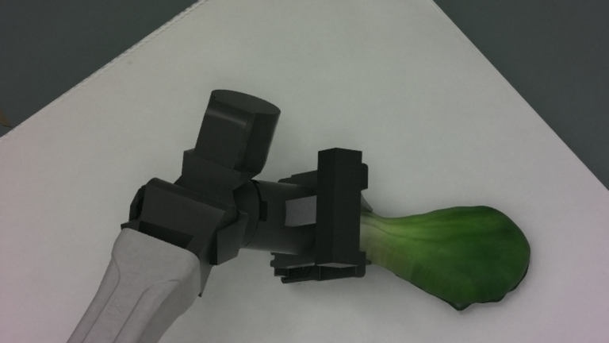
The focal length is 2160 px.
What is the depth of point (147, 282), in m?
1.59
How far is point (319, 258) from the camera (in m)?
1.68
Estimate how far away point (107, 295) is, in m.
1.59
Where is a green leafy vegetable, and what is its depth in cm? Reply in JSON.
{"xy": [456, 256], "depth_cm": 182.1}
